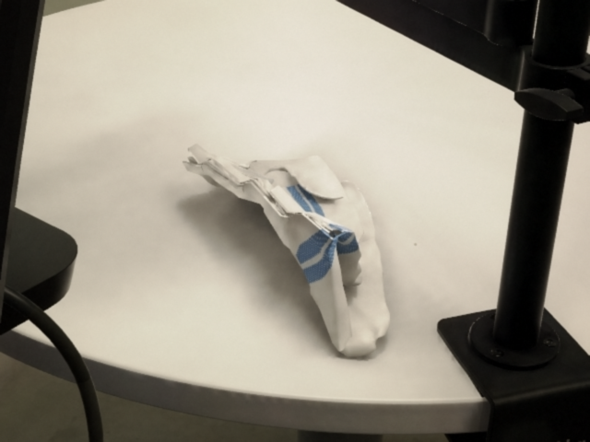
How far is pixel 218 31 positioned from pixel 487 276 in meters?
0.574

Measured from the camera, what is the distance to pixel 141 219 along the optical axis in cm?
73.8

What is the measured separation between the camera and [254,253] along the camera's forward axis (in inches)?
27.40

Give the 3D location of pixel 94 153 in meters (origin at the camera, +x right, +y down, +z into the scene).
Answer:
(-0.175, -0.059, 0.839)

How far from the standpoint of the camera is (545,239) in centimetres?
54.4

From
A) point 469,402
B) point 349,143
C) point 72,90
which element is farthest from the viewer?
point 72,90

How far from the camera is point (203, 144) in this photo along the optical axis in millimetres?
859

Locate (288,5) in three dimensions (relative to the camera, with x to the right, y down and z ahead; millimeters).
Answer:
(-9, -273, 1224)

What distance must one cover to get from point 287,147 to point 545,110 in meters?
0.399

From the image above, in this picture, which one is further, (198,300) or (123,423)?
(123,423)

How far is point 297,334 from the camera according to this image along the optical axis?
611mm

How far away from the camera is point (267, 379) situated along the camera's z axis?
1.873 feet

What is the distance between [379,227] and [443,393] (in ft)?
0.642

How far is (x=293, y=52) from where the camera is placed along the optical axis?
107.1 centimetres

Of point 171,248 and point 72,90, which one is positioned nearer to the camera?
point 171,248

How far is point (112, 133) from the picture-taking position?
87.5 centimetres

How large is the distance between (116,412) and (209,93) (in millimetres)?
812

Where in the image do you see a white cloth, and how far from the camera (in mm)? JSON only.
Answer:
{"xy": [312, 224], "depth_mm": 587}
